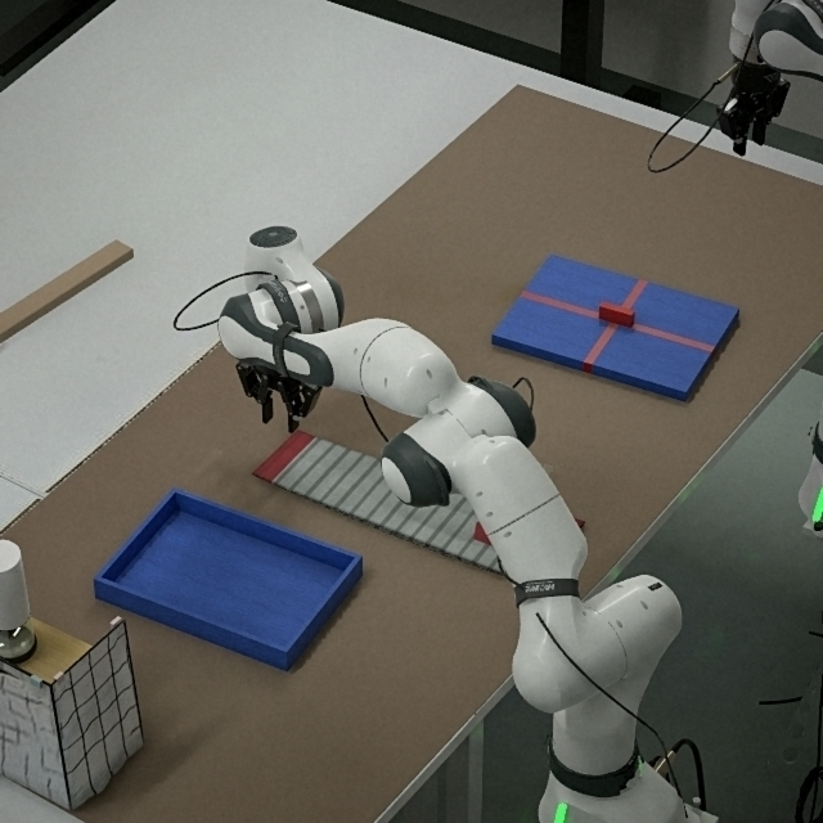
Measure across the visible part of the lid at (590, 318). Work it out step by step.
True span ≈ 33.7 cm
Edges: (518, 297), (714, 355)
Span in the image = √((714 - 518)² + (355 - 297)²) = 204 px
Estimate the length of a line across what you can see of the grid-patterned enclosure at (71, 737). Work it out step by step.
True span ≈ 23.0 cm
Edges: (70, 636), (73, 808)
Span in the image = √((73 - 70)² + (808 - 636)²) = 172 px
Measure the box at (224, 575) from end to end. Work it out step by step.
True span ≈ 32.7 cm
Edges: (128, 538), (330, 616)
Span in the image = √((330 - 128)² + (616 - 538)²) = 217 px
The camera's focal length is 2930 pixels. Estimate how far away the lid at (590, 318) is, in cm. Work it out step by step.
Depth = focal length × true span / span in the image = 2930 × 33.7 / 204 = 484.0 cm
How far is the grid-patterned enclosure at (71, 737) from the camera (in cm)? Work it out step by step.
Depth = focal length × true span / span in the image = 2930 × 23.0 / 172 = 391.8 cm
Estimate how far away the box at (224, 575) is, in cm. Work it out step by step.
Depth = focal length × true span / span in the image = 2930 × 32.7 / 217 = 441.5 cm
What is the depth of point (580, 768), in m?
3.919
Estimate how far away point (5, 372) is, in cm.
460.4
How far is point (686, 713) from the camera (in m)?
5.003
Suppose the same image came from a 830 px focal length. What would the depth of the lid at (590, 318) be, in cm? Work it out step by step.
Depth = focal length × true span / span in the image = 830 × 33.7 / 204 = 137.1 cm
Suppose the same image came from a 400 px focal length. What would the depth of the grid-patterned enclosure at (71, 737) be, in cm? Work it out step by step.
Depth = focal length × true span / span in the image = 400 × 23.0 / 172 = 53.5 cm
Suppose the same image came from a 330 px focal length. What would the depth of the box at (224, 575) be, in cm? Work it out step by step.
Depth = focal length × true span / span in the image = 330 × 32.7 / 217 = 49.7 cm
